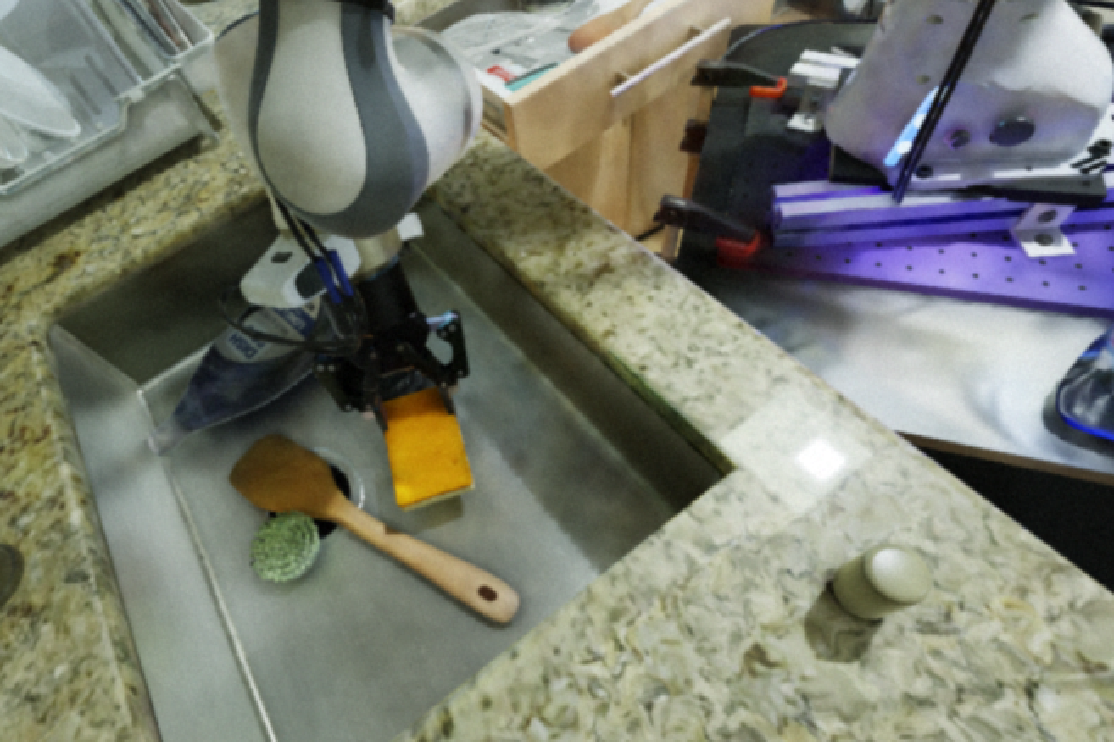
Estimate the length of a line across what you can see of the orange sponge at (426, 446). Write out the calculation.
Physical size ≈ 7.2 cm
Endpoints: (388, 457), (462, 437)
Size in the image = √((462 − 388)² + (457 − 437)²) = 77 px
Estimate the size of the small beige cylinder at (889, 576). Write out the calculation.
Physical size ≈ 5.0 cm
Endpoints: (835, 597), (924, 564)
Size in the image = √((924 − 835)² + (597 − 564)²) = 95 px
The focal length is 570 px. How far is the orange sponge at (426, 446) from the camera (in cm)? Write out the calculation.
Depth = focal length × physical size / size in the image = 570 × 7.2 / 77 = 53.3 cm
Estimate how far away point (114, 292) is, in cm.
59.6
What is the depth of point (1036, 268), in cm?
50.8
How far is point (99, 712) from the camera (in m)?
0.356
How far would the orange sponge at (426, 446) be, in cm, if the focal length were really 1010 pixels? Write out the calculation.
Depth = focal length × physical size / size in the image = 1010 × 7.2 / 77 = 94.4 cm
